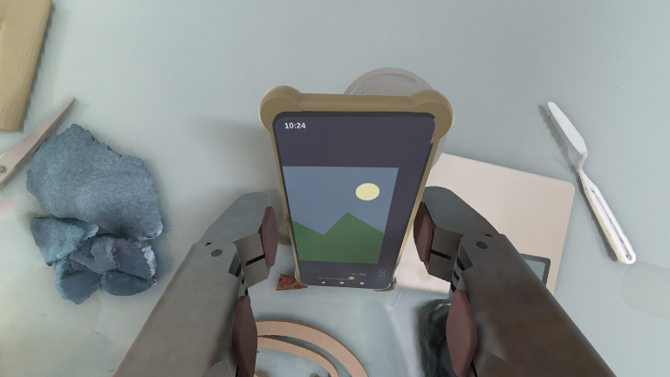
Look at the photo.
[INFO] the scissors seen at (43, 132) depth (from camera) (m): 0.19
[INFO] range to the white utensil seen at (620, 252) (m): 0.27
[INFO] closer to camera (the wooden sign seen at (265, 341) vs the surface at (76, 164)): surface at (76, 164)
